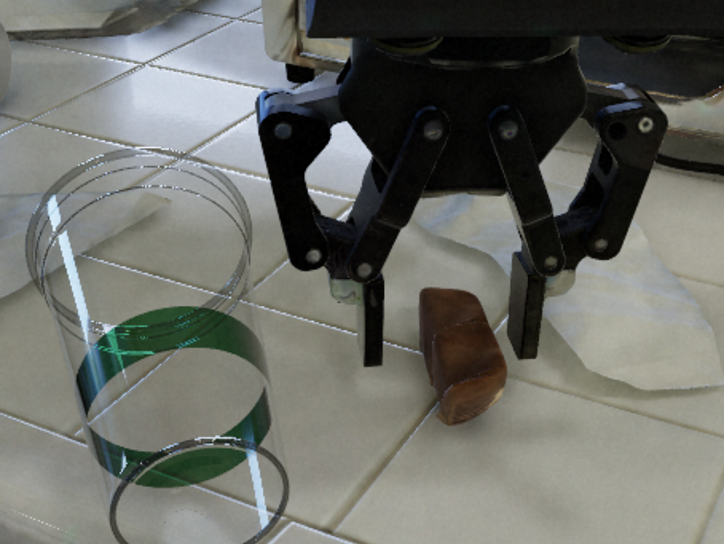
What depth would a depth sensor at the camera report for pixel <552, 61>? No need to be exact. -> 15in
Looking at this photo, what's the depth of the clear container near <174, 283>? No need to be exact. -> 15in
So how far away from us is pixel <251, 45> in this picture? No need to be exact. -> 32in
How far is pixel <552, 61> from the clear container near <174, 283>? No need to be exact. -> 6in
In terms of depth, which comes first from the camera: pixel <330, 442> or pixel <163, 134>? -> pixel <330, 442>
